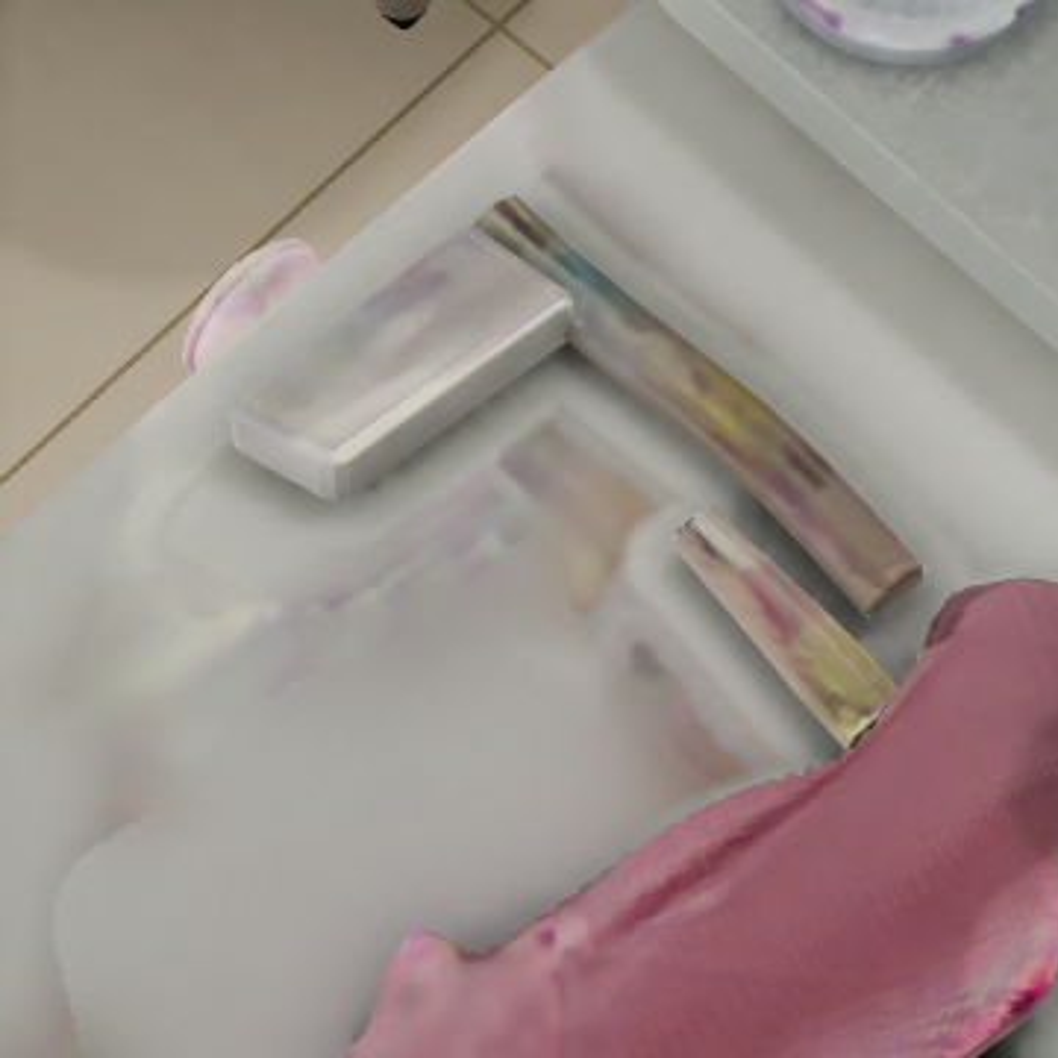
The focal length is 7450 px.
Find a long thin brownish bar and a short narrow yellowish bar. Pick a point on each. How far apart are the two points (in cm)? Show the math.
Long thin brownish bar: at (653, 362), depth ≈ 163.5 cm
Short narrow yellowish bar: at (856, 680), depth ≈ 159.9 cm
Offset in the image plane ≈ 8.2 cm
Depth offset = 163.5 - 159.9 = 3.6 cm
Straight-line distance = √(offset in the image plane² + depth offset²) = √(8.2² + 3.6²) = 9.0 cm
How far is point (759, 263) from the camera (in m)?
1.662
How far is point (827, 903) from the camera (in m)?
1.563
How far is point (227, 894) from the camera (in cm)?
158.8
